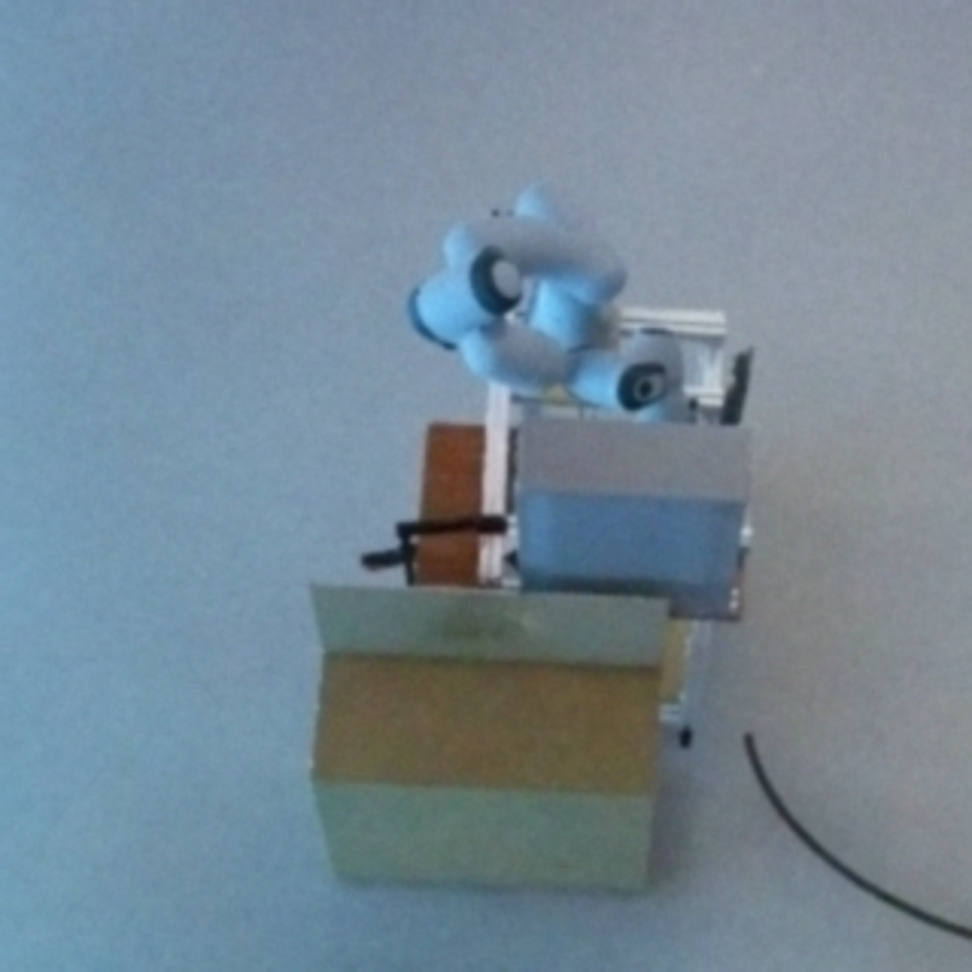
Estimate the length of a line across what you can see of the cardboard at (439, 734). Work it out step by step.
Actual size ≈ 62.5 cm
Edges: (316, 729), (658, 744)
Size in the image = √((658 − 316)² + (744 − 729)²) = 342 px
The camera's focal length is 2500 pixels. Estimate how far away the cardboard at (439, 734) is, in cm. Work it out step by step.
Distance from the camera = focal length × actual size ÷ size in the image = 2500 × 62.5 ÷ 342 = 456.9 cm
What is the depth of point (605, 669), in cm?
467.2
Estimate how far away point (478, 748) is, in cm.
458.3
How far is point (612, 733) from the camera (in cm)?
461.7
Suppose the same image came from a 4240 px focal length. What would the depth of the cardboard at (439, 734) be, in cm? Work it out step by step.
Distance from the camera = focal length × actual size ÷ size in the image = 4240 × 62.5 ÷ 342 = 774.9 cm
